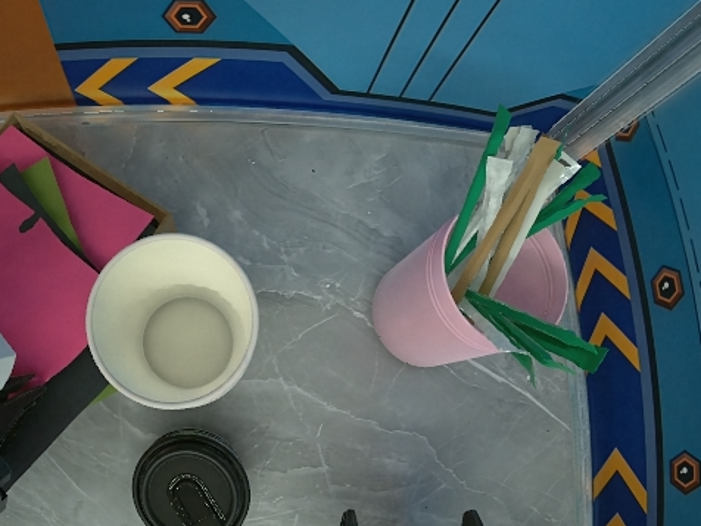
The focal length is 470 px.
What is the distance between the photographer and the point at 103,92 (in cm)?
42.7

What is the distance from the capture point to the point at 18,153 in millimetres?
334

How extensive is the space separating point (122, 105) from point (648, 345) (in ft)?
2.082

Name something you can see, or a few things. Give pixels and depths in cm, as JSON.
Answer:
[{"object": "green straw", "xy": [455, 242], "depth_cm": 31.2}, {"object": "pink straw holder cup", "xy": [404, 307], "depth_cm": 35.3}, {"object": "white strip", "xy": [494, 167], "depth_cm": 26.1}]

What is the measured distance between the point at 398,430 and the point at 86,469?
282 millimetres

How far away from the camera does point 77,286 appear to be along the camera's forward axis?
11.99 inches

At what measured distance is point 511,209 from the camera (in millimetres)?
283

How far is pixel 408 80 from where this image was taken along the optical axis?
46.7 cm

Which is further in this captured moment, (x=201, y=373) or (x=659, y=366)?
(x=659, y=366)

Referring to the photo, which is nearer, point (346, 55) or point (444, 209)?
point (346, 55)

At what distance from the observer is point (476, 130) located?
56.2cm

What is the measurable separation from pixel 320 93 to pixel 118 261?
0.329 meters

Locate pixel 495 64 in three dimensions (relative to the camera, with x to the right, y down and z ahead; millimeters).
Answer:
(150, -207, 440)

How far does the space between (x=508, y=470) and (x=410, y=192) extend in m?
0.306

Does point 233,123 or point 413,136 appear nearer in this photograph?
point 233,123

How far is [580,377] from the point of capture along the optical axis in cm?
52.4

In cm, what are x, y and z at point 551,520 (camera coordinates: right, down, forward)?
(21.6, 27.7, 41.7)

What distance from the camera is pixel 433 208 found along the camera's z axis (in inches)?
19.06
